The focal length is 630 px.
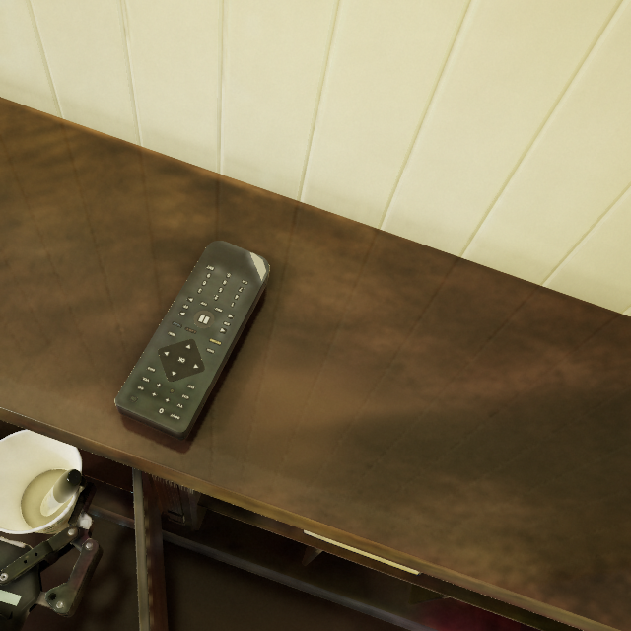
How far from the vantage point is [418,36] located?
43.0cm

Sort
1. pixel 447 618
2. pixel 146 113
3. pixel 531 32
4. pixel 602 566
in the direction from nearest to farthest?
1. pixel 531 32
2. pixel 602 566
3. pixel 146 113
4. pixel 447 618

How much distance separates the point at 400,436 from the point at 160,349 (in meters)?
0.194

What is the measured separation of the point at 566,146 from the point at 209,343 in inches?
11.99

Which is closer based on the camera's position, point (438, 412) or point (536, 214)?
point (438, 412)

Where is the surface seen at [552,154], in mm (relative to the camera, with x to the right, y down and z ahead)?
(181, -123, 478)

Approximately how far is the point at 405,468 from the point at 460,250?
232 millimetres

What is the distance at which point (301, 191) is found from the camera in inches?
23.74

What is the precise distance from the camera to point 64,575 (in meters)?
0.631

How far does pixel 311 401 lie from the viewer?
48.6 centimetres

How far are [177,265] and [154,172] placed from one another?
0.335ft

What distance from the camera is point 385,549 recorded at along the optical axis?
0.444 m

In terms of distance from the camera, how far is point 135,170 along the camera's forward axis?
1.853 ft

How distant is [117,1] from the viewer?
481 mm

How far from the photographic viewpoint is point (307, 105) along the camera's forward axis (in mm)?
511

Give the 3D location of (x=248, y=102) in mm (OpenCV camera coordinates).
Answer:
(-56, -179, 526)

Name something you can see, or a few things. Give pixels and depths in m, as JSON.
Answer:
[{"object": "black remote control", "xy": [172, 380], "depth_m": 0.449}, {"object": "small desk cabinet door", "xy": [149, 536], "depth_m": 0.484}]

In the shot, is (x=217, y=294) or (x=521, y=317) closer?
(x=217, y=294)
